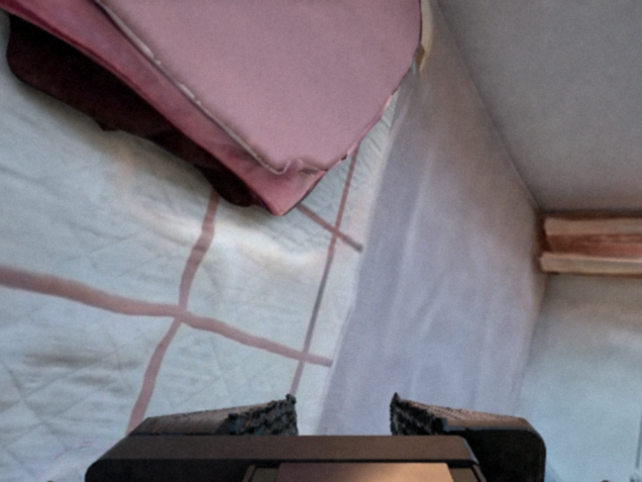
Q: The point at (343, 184) and the point at (179, 116), which one is more close to the robot fingers?
A: the point at (179, 116)
